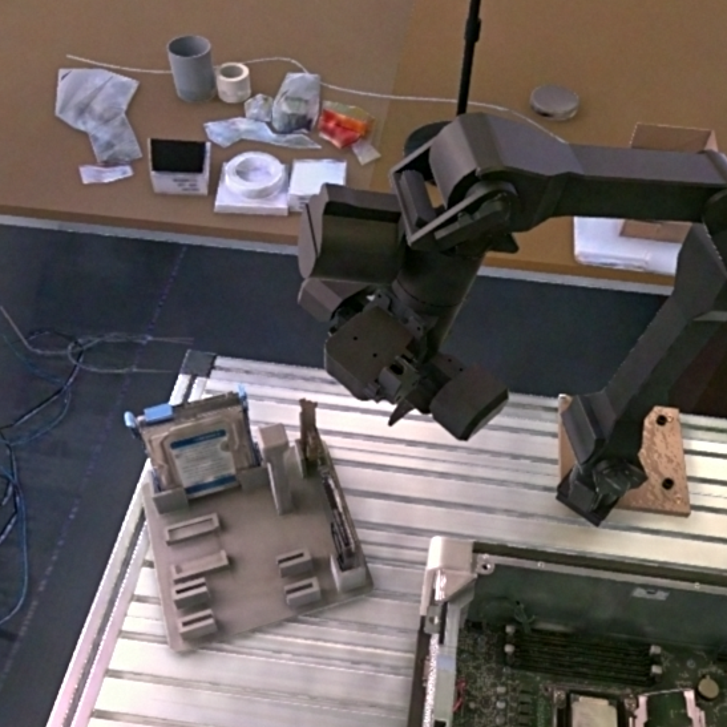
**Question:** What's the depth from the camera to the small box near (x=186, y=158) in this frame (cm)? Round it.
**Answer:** Estimated at 140 centimeters.

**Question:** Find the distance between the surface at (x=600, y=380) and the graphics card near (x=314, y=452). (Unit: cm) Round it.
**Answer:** Best guess: 139 centimeters.

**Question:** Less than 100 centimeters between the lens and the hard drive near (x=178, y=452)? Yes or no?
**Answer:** Yes.

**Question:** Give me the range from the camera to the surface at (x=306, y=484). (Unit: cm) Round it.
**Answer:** Looks like 93 centimeters.

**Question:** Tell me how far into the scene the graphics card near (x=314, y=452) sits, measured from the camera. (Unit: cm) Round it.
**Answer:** Estimated at 91 centimeters.

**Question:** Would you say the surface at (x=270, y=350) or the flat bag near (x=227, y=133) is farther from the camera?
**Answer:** The surface at (x=270, y=350) sits farther back.

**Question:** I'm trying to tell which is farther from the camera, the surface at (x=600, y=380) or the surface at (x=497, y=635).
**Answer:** The surface at (x=600, y=380) is further.

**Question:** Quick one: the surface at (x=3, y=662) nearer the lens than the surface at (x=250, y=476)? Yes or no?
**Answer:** No.

